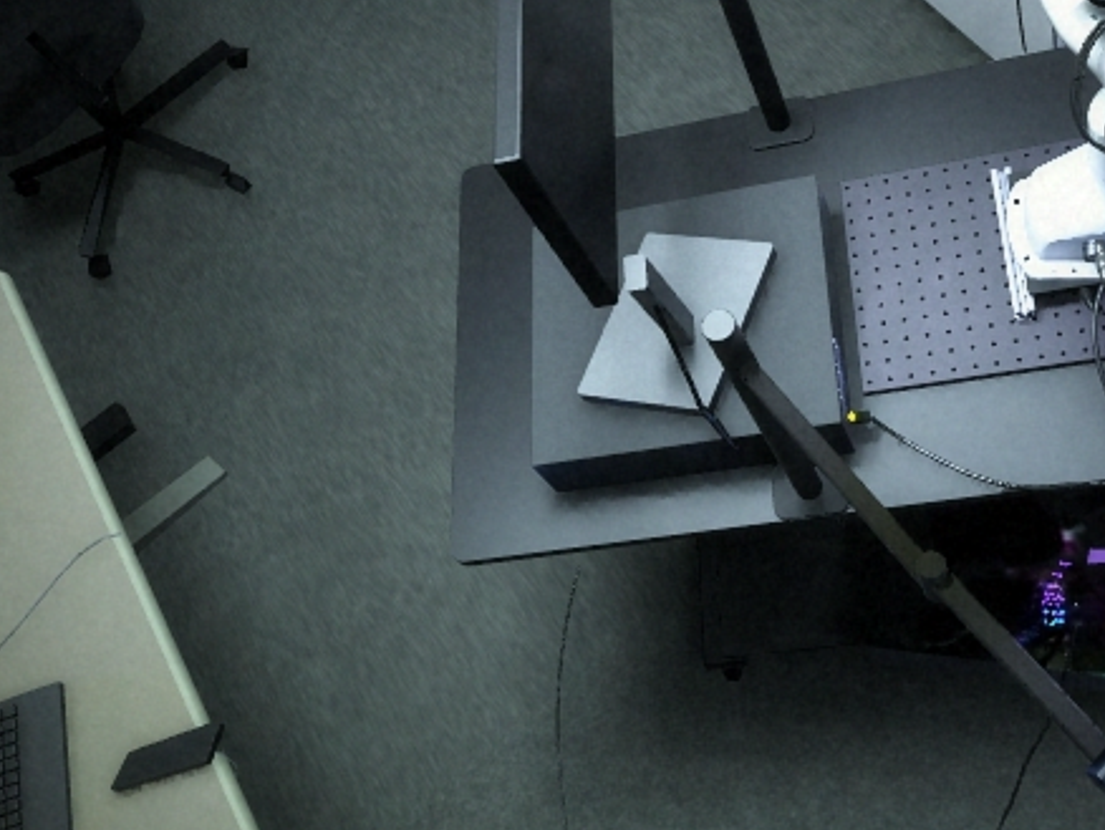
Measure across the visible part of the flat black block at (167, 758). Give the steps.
True size ≈ 14.8 cm
Edge pixels: (116, 777), (219, 740)
Apparent size = √((219 - 116)² + (777 - 740)²) = 109 px
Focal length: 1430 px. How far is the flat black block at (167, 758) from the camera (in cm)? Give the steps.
Distance = focal length · true size / apparent size = 1430 · 14.8 / 109 = 194.2 cm
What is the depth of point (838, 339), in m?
1.736
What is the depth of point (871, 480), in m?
1.696
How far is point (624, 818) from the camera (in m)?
2.363
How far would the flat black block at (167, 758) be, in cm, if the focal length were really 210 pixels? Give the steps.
Distance = focal length · true size / apparent size = 210 · 14.8 / 109 = 28.5 cm
